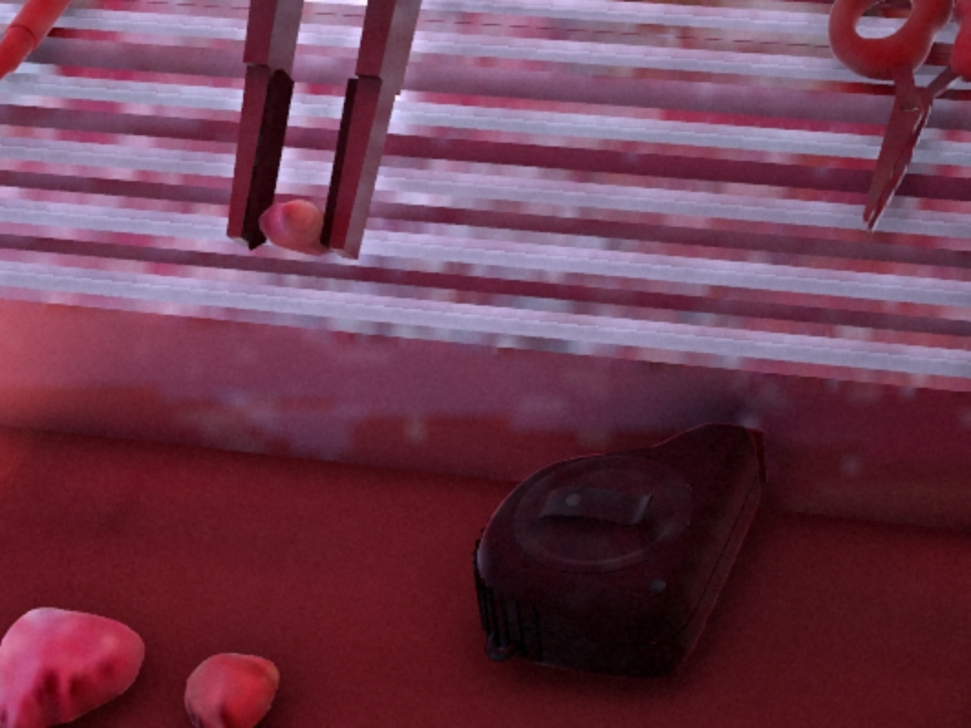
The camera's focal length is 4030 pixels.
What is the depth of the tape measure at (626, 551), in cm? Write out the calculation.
Physical size: about 7.1 cm
Edges: (473, 551), (738, 551)
Size in the image = 738 - 473 = 265 px
Depth = focal length * physical size / size in the image = 4030 * 7.1 / 265 = 108.0 cm
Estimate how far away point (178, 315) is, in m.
1.115
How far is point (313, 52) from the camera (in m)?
1.220
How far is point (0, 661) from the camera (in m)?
1.043
